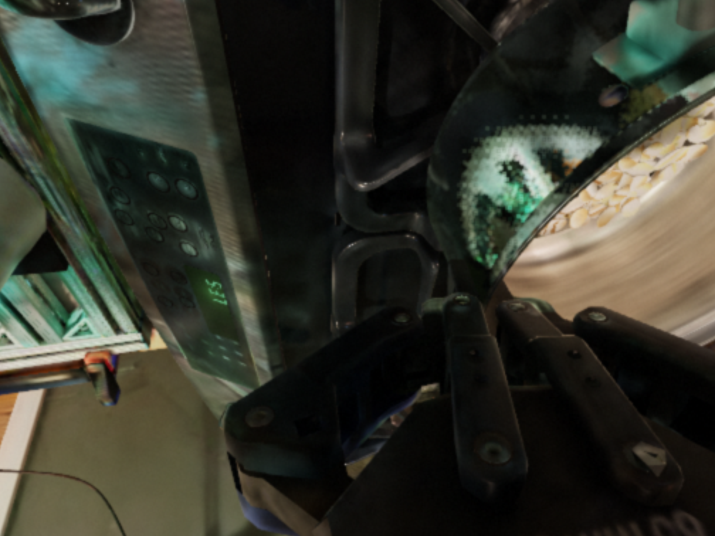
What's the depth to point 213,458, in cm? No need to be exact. 97 cm
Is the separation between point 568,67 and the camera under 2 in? No
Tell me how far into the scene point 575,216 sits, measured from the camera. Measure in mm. 241 mm
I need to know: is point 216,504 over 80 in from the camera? No
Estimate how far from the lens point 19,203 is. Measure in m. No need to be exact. 0.35 m
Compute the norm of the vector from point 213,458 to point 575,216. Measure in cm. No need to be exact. 96 cm
